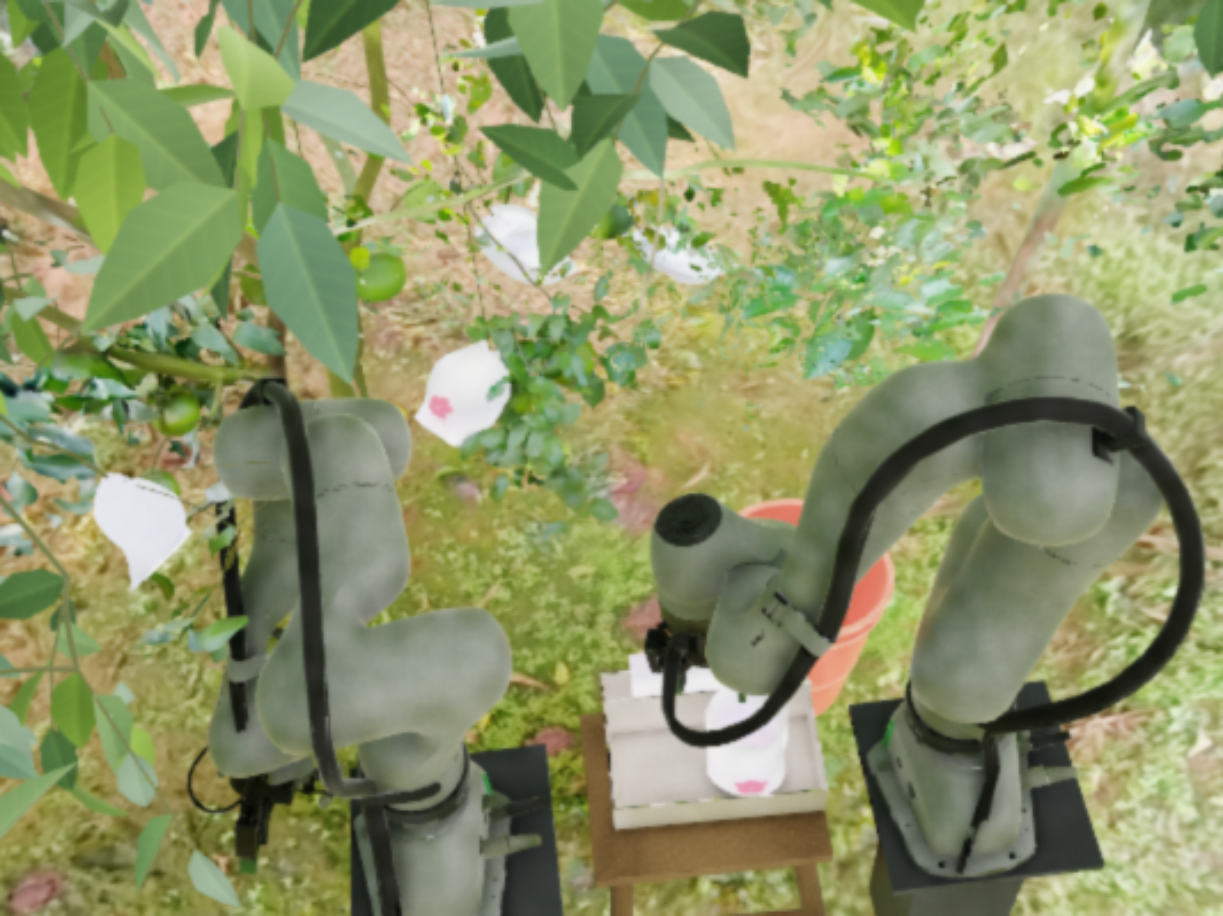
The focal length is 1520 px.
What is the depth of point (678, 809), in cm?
186.7
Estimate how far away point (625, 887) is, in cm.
192.1
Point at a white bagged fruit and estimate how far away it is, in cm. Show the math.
Pixel: (129, 510)
Opposite edges: (110, 537), (181, 502)
Size in the image = sqrt((181 - 110)**2 + (537 - 502)**2) = 79 px
True size ~ 8.1 cm
Distance = focal length * true size / size in the image = 1520 * 8.1 / 79 = 155.8 cm
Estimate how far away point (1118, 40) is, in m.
1.853
